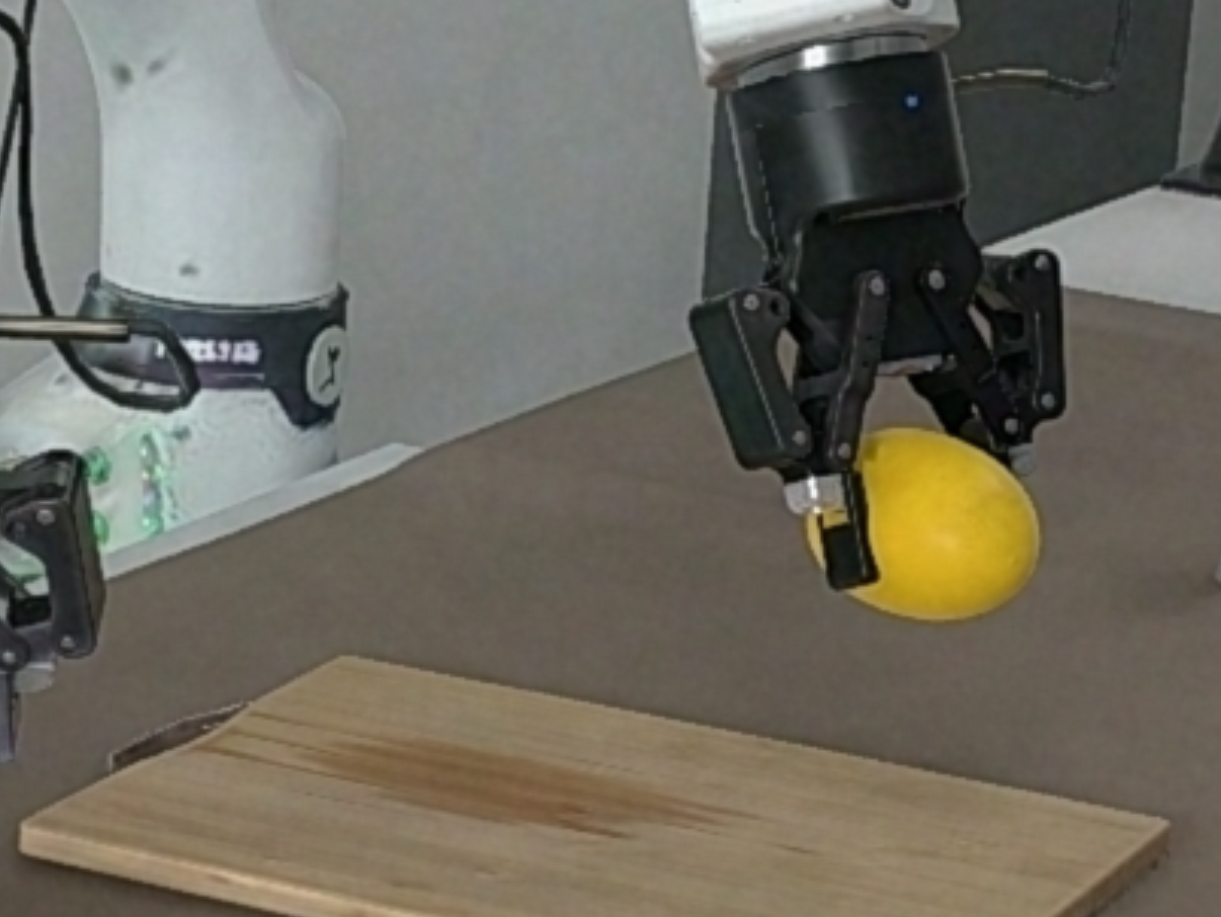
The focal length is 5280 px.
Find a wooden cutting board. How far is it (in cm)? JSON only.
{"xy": [712, 851], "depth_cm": 180.7}
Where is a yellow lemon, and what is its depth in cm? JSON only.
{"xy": [943, 560], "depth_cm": 174.5}
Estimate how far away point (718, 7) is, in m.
1.709
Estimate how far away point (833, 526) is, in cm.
176.7
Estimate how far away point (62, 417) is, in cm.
243.0
